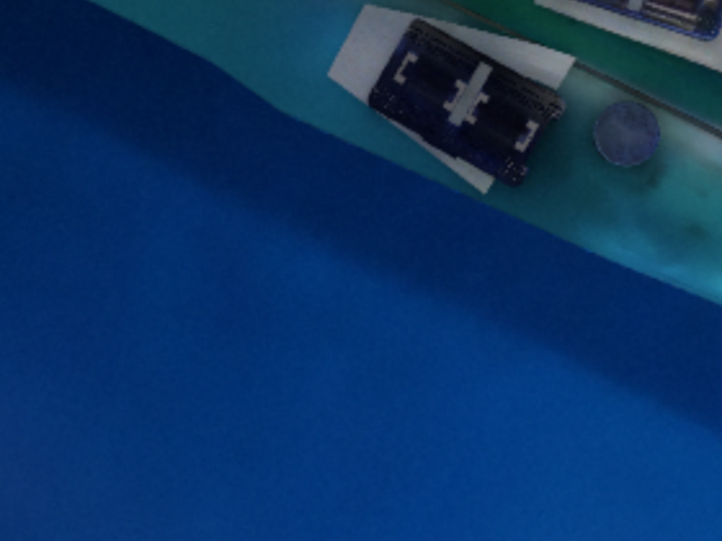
Question: What is the depth value of the white mat at (372, 21)?
(A) 166 cm
(B) 65 cm
(C) 104 cm
Answer: C

Question: Compute the depth of the spot at pixel (689, 24) in camera coordinates.
(A) 194 cm
(B) 95 cm
(C) 277 cm
(D) 136 cm
Answer: B

Question: Camera-to-spot at pixel (506, 9) range?
(A) 46 cm
(B) 220 cm
(C) 101 cm
Answer: C

Question: Give me the range from the camera to the spot at pixel (638, 109).
(A) 60 cm
(B) 97 cm
Answer: B

Question: Is it more than 200 cm from the camera to the spot at pixel (429, 112)?
(A) Yes
(B) No
Answer: B

Question: Could you work out the distance between the white mat at (372, 21) and the spot at pixel (643, 233)?
(A) 95 cm
(B) 56 cm
(C) 162 cm
(D) 33 cm
Answer: B

Question: The spot at pixel (380, 106) — depth?
(A) 72 cm
(B) 104 cm
Answer: B

Question: is the camera less than 190 cm away from the spot at pixel (684, 202)
(A) No
(B) Yes
Answer: B

